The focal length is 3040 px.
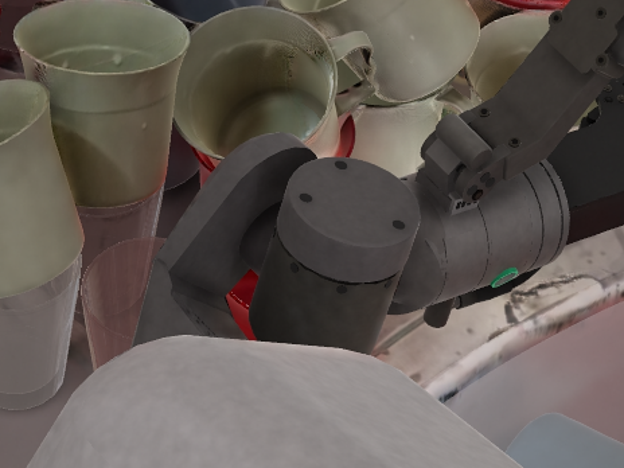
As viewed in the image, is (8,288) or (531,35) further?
(531,35)

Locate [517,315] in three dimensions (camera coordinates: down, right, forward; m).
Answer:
(0.044, 0.111, 1.643)

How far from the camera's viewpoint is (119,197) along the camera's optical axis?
5.045 feet

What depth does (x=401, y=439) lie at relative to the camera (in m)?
0.794

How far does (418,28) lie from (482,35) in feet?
0.257

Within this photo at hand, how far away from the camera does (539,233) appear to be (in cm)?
132.6

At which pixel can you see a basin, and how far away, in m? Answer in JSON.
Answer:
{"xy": [447, 382], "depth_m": 1.614}

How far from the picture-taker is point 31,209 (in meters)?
1.480

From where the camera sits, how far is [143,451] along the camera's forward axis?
0.761 metres

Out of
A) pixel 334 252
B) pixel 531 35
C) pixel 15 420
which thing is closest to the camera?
pixel 334 252

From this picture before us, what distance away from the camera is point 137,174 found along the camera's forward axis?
1536 millimetres

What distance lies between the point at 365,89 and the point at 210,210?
1.170 ft

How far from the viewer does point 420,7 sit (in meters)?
1.595

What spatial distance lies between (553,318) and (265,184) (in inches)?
15.72

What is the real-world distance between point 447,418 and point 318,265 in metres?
0.414

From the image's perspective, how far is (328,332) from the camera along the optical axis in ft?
4.176

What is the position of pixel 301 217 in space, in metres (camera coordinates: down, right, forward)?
(-0.007, -0.004, 1.247)

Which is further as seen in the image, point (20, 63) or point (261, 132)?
point (20, 63)
